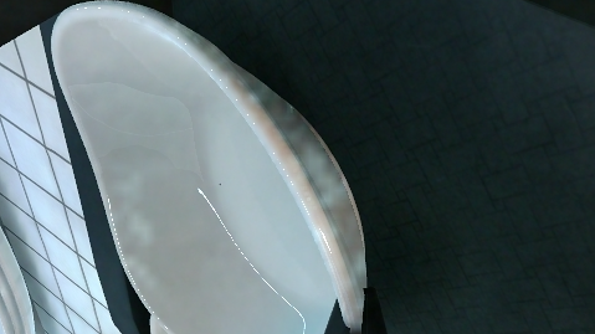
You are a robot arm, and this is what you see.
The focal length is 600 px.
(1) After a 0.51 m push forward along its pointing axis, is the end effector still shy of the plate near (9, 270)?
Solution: no
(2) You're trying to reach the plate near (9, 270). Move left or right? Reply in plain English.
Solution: left
